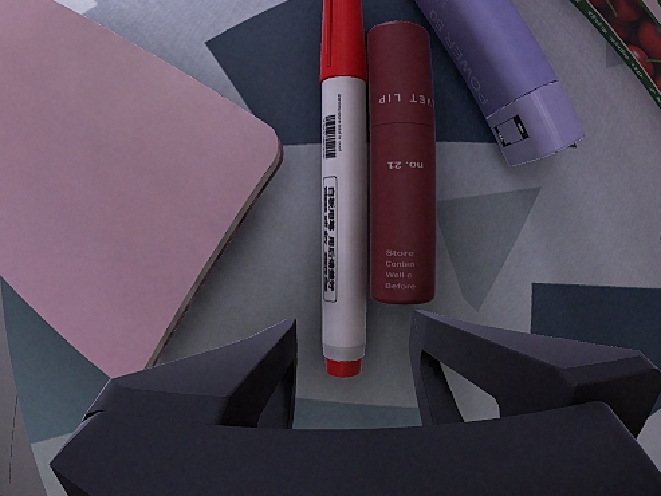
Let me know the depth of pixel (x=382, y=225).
Approximately 12.3 cm.
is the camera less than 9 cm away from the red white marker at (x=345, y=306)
No.
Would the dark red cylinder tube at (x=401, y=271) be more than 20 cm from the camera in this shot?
No.
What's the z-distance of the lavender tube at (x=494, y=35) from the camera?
Approximately 10.3 cm.
